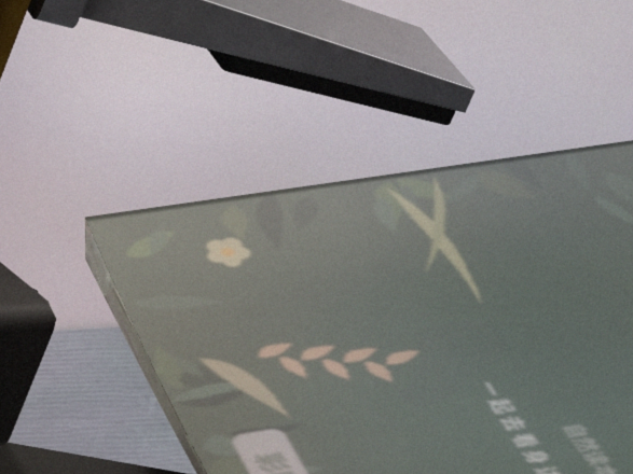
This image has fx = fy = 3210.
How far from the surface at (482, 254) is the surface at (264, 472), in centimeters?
7.7 cm
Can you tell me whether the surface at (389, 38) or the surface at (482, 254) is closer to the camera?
The surface at (389, 38)
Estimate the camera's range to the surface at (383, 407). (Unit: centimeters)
54.9 cm
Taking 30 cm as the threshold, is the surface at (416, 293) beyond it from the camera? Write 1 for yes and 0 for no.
1
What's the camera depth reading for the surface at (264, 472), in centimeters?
53.2 cm
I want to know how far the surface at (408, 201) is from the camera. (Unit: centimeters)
59.8 cm
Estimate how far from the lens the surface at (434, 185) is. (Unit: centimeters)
60.2 cm
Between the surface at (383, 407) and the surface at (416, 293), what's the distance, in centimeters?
3.4 cm
